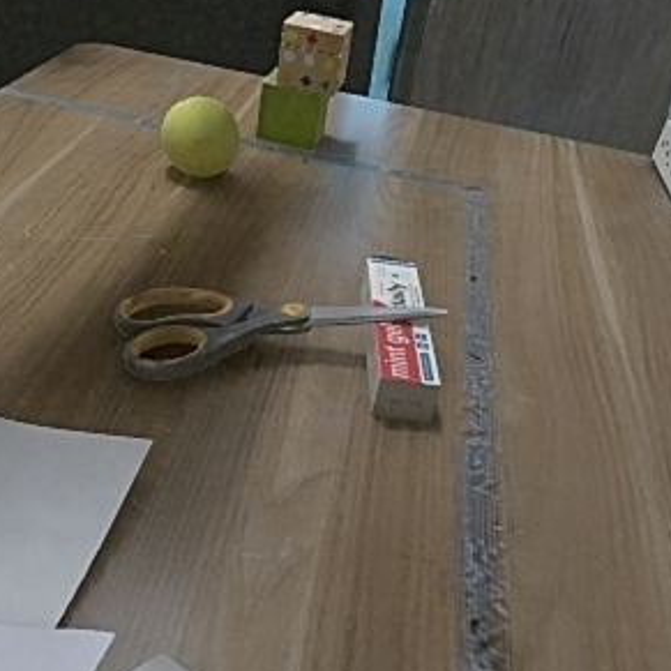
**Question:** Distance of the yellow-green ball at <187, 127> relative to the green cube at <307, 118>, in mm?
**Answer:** 158

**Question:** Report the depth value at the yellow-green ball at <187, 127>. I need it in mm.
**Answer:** 702

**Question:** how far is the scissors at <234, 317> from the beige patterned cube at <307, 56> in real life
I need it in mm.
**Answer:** 365

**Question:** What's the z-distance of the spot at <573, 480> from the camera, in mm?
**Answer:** 474

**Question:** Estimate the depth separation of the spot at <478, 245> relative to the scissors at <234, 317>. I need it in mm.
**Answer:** 197

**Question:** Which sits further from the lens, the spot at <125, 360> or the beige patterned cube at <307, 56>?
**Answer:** beige patterned cube at <307, 56>

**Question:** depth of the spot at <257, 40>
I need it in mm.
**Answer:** 2144

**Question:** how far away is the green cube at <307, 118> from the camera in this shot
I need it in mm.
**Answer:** 825

